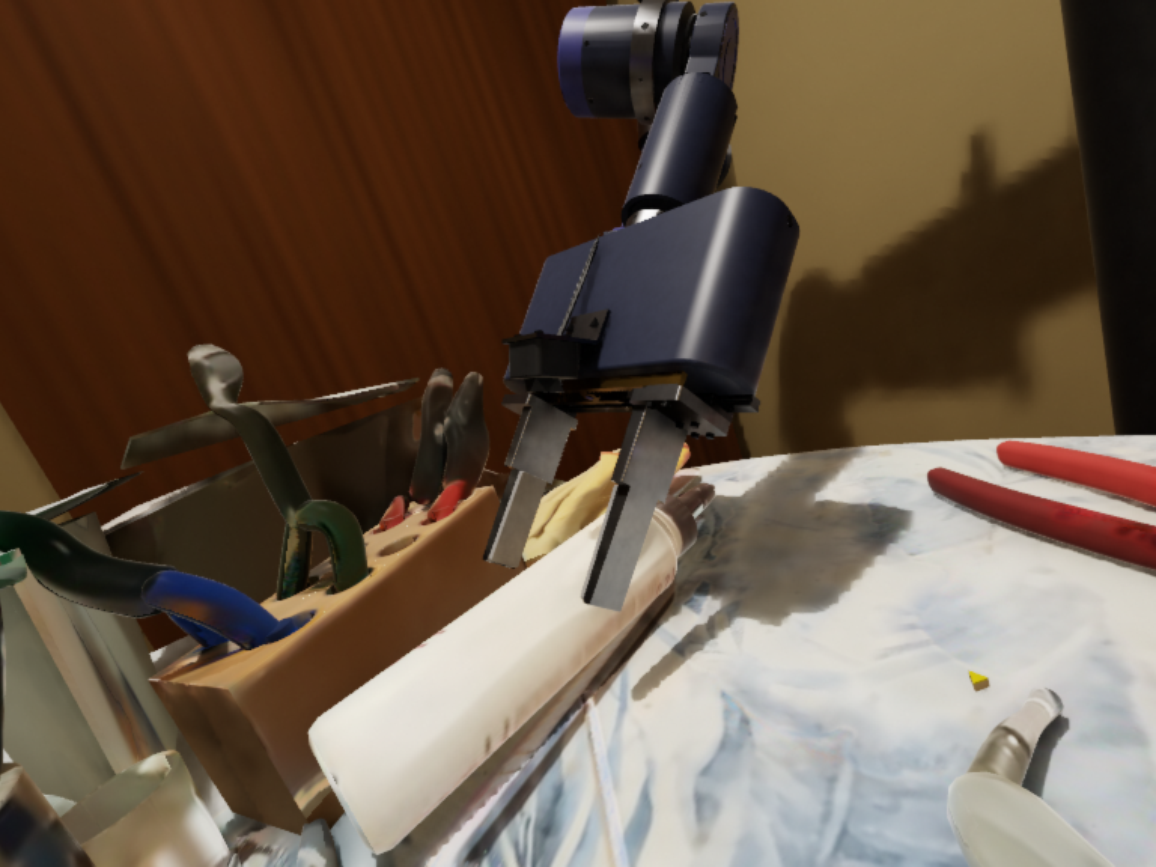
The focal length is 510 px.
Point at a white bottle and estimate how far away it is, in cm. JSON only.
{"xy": [470, 693], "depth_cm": 19.0}
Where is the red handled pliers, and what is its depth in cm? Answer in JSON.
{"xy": [1147, 541], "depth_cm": 18.0}
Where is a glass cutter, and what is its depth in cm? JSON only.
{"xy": [1004, 806], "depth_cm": 11.1}
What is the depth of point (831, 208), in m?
1.075
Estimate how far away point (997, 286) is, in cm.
88.7
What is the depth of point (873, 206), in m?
1.004
